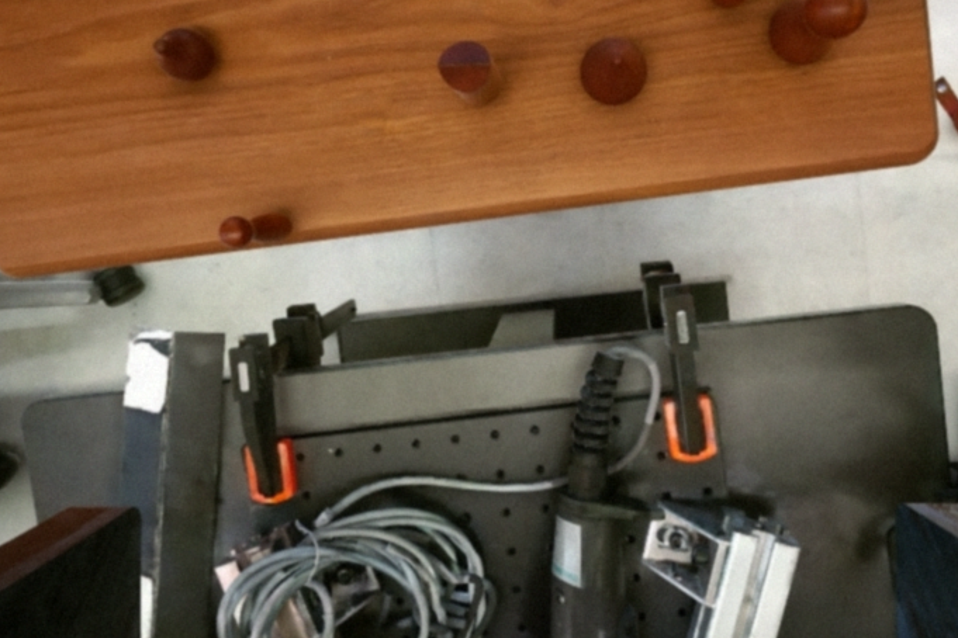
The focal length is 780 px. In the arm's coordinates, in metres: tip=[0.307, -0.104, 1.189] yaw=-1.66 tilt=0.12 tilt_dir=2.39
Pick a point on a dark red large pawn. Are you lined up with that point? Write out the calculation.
Dark red large pawn: at (823, 14)
Where the gripper would land: (563, 219)
Error right in the picture ≈ 0.134 m
Error up in the picture ≈ 0.133 m
Picture right, in the arm's axes = (cos(yaw), sin(yaw)) = (cos(-1.66), sin(-1.66)) = (-0.089, -0.996)
Picture up, in the arm's axes = (-sin(yaw), cos(yaw)) = (0.996, -0.089)
Move = error right × picture right + error up × picture up = 0.134 × (-0.089, -0.996) + 0.133 × (0.996, -0.089) = (0.121, -0.145) m
Goal = tip + move = (0.307, -0.104) + (0.121, -0.145) = (0.428, -0.249) m
Length of the move = √(0.121² + (-0.145)²) = 0.189 m
Lined up (within 0.02 m)? 0.189 ≥ 0.02, so no
